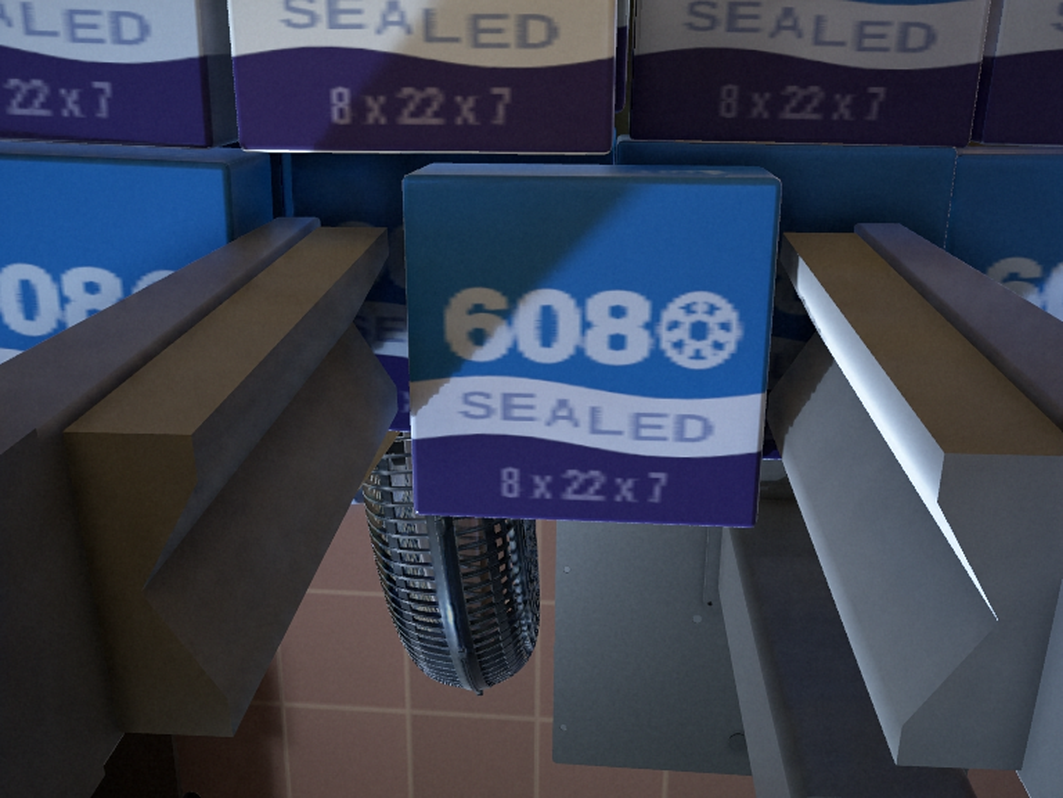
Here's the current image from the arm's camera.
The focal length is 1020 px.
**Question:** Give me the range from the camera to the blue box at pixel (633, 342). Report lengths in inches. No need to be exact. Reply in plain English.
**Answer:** The depth of the blue box at pixel (633, 342) is 4 inches.

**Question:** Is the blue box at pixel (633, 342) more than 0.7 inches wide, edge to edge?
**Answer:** yes

